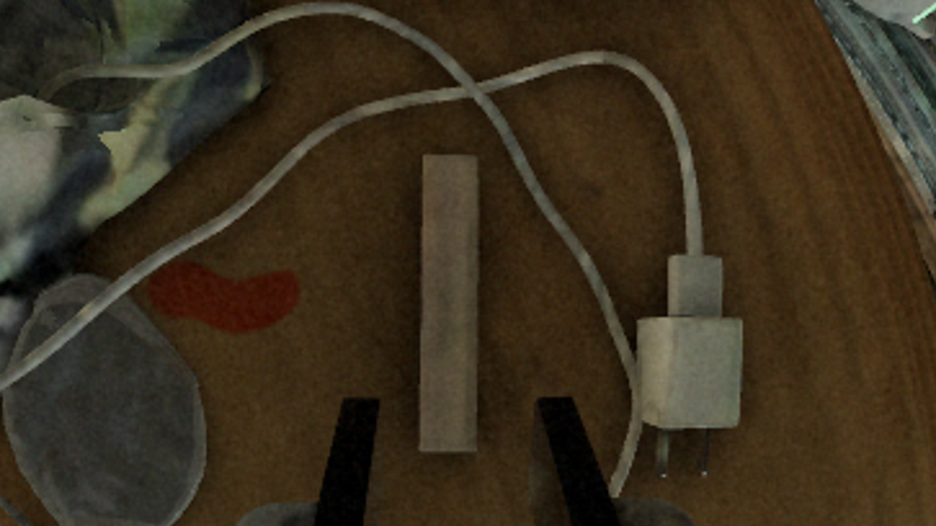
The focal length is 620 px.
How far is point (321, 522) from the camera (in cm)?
7.7
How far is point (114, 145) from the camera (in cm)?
15.8
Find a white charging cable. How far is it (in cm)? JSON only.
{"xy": [697, 300], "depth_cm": 15.6}
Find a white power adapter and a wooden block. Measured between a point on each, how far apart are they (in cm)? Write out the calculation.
White power adapter: pixel (687, 351), depth ≈ 15.1 cm
Wooden block: pixel (439, 282), depth ≈ 15.4 cm
Difference in the image plane ≈ 6.6 cm
Depth difference = 15.4 − 15.1 = 0.3 cm
Total distance = √(difference in the image plane² + depth difference²) = √(6.6² + 0.3²) = 6.6 cm
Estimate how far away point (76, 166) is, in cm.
15.3
